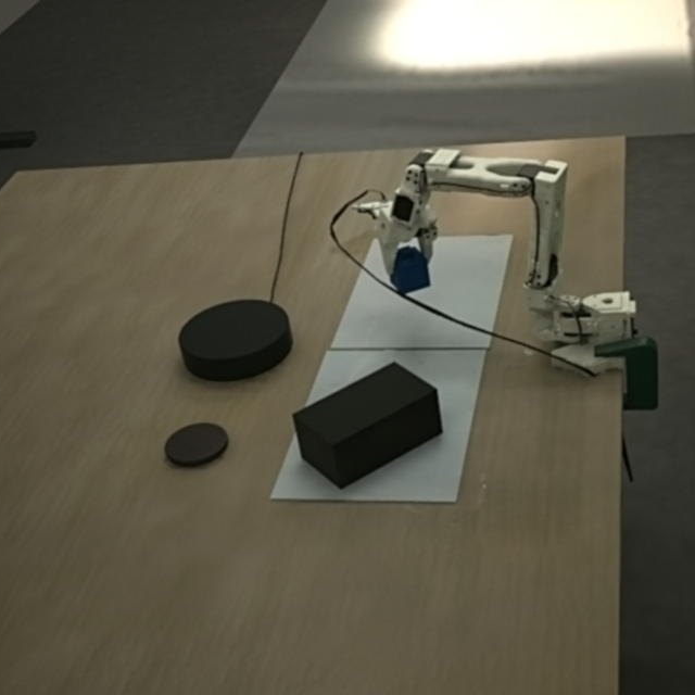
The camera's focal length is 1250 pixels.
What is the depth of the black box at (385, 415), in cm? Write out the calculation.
Actual span ≈ 17.5 cm
Opposite edges: (302, 459), (437, 389)
Span in the image = √((437 − 302)² + (459 − 389)²) = 152 px
Distance from the camera = focal length × actual span ÷ span in the image = 1250 × 17.5 ÷ 152 = 143.9 cm
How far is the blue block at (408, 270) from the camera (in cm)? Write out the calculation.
Actual span ≈ 5.8 cm
Opposite edges: (405, 246), (411, 291)
Span in the image = √((411 − 405)² + (291 − 246)²) = 45 px
Distance from the camera = focal length × actual span ÷ span in the image = 1250 × 5.8 ÷ 45 = 161.1 cm
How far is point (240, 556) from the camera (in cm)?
133.0
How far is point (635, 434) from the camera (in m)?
2.611
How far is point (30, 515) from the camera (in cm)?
144.4
